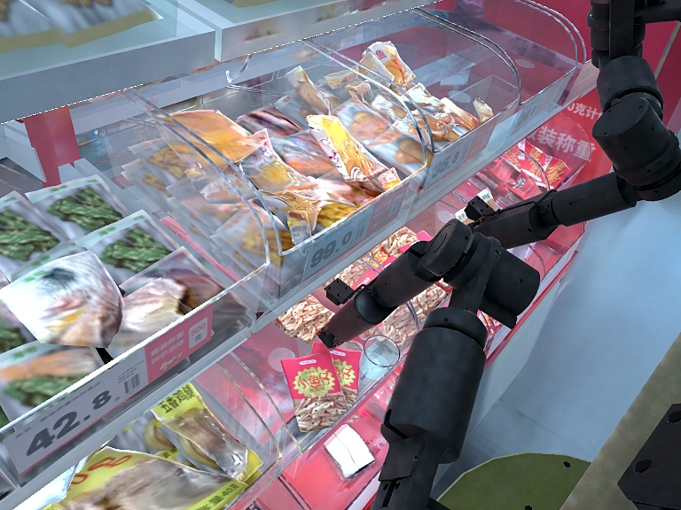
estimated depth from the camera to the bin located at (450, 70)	822 mm
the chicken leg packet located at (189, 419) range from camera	630 mm
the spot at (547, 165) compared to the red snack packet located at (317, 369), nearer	the red snack packet located at (317, 369)
